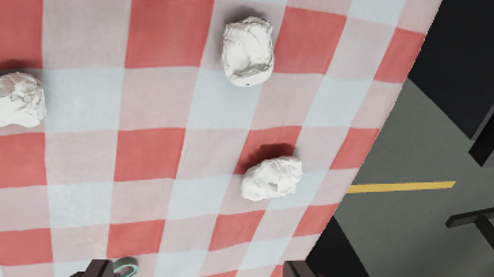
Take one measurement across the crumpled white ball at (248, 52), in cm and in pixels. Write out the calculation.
True size ~ 2.6 cm
Opposite edges: (220, 52), (273, 52)
Size in the image = 273 - 220 = 53 px
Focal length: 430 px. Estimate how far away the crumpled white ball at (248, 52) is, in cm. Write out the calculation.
Depth = focal length * true size / size in the image = 430 * 2.6 / 53 = 21.1 cm
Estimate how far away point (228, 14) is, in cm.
20.4
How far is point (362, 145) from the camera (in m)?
0.307
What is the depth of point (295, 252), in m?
0.393
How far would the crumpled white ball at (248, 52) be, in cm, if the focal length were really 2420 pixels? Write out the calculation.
Depth = focal length * true size / size in the image = 2420 * 2.6 / 53 = 118.7 cm
